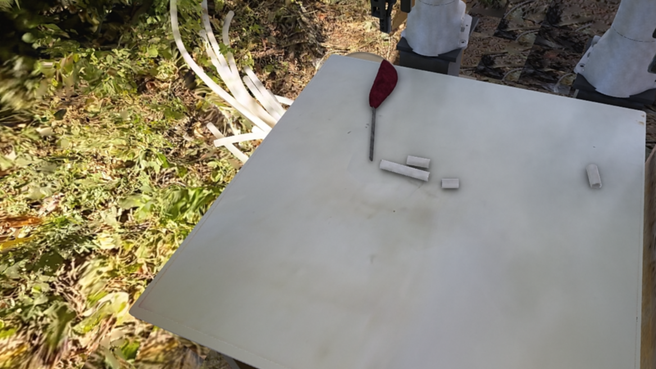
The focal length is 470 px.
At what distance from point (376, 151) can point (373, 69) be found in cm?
30.1

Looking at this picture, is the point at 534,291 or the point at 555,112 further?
the point at 555,112

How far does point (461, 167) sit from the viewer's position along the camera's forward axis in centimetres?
103.8

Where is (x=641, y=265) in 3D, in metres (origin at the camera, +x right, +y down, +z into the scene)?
(0.563, 0.146, 0.858)

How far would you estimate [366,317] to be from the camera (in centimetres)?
83.9

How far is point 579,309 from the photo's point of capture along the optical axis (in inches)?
32.16

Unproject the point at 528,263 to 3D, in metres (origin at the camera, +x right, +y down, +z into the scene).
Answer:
(0.371, 0.147, 0.880)

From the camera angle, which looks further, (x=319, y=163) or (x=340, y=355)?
(x=319, y=163)

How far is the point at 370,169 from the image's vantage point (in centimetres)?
105.8

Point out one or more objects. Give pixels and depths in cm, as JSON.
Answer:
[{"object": "long white pipe", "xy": [423, 174], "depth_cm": 101.0}, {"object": "cloth-wrapped hacksaw blade", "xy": [382, 82], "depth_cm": 120.4}]

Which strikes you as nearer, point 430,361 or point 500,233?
point 430,361

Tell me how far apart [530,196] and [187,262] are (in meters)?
0.714

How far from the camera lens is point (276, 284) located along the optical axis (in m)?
0.895

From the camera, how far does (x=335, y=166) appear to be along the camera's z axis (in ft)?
3.514

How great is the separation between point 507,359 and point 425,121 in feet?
1.874

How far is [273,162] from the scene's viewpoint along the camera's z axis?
109.7 cm

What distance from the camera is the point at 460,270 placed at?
88.2cm

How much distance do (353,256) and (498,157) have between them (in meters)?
0.403
